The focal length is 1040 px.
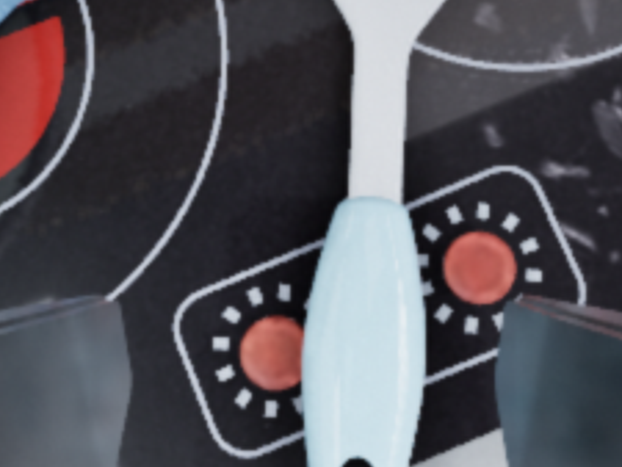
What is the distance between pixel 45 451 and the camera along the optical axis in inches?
2.93

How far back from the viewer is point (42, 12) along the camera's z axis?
181 mm

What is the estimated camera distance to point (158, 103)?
0.180 m

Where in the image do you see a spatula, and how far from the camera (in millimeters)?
(360, 413), 166 millimeters

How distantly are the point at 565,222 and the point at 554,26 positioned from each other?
0.112 ft

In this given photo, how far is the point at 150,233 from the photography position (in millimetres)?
180

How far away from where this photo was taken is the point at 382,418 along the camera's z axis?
6.55 inches

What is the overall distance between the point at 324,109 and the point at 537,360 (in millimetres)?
104

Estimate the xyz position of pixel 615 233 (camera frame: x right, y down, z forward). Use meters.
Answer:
(0.052, 0.000, 0.177)

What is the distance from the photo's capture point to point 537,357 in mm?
81

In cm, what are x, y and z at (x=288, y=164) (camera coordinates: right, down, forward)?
(-0.4, -1.2, 17.9)

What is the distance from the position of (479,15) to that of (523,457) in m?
0.107

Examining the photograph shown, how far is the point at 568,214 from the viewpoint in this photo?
6.97 inches

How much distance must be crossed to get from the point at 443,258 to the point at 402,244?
11mm

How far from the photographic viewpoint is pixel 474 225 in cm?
17.8
